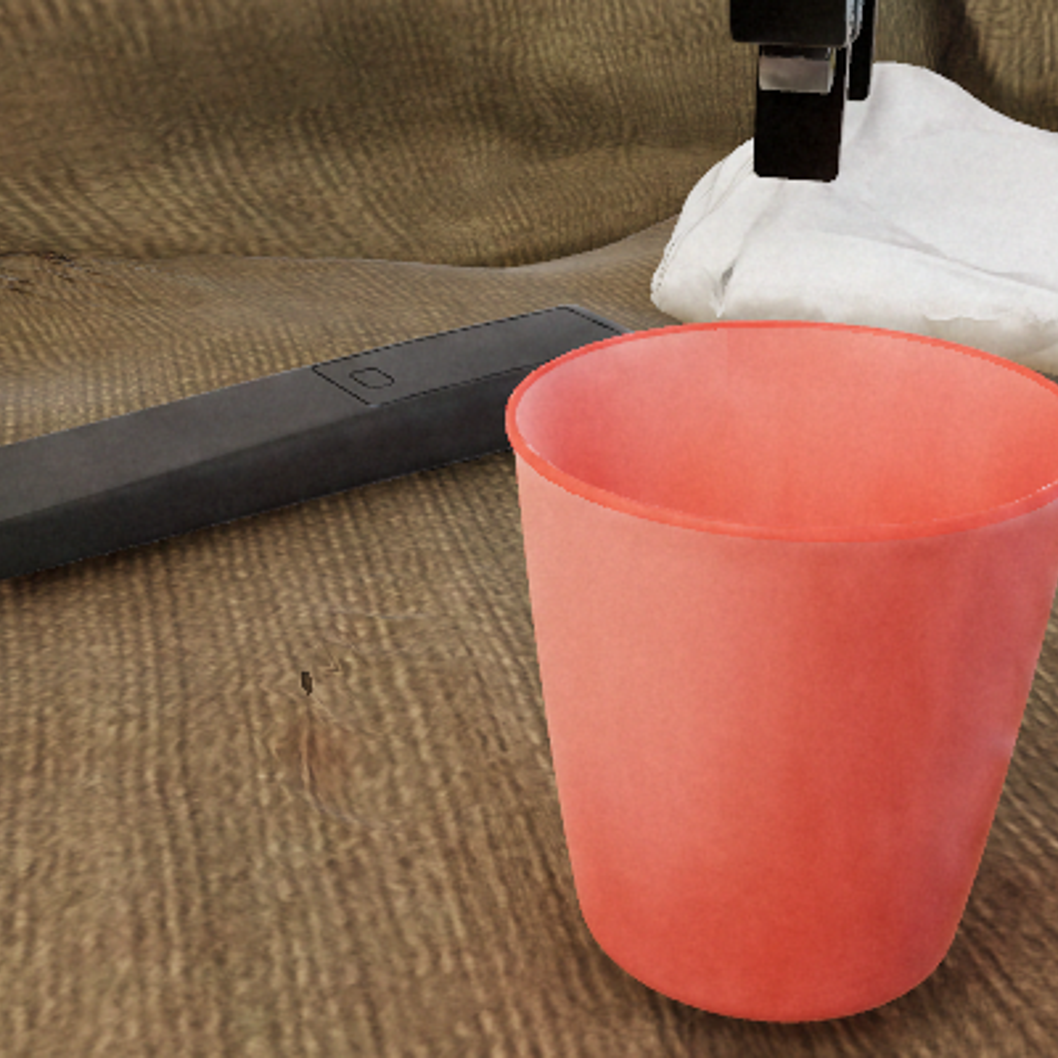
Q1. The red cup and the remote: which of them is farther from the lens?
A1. the remote

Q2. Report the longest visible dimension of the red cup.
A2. 10.3 centimeters

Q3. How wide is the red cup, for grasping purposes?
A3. 6.5 centimeters

